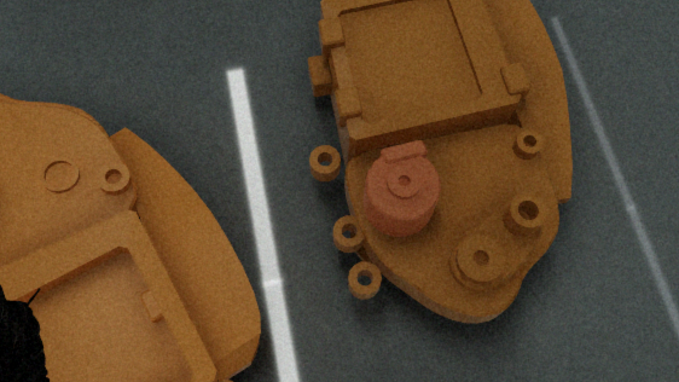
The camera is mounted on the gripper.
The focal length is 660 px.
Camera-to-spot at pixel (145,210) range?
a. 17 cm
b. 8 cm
a
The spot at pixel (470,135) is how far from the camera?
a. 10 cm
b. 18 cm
b
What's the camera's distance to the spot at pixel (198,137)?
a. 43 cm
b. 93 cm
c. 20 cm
c
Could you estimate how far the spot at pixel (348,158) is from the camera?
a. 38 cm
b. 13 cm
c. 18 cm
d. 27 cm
c
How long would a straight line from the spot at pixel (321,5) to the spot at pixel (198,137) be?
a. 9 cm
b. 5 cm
b
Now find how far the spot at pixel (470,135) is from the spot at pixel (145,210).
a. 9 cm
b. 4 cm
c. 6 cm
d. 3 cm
a
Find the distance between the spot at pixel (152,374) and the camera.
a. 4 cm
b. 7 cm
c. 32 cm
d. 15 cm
d
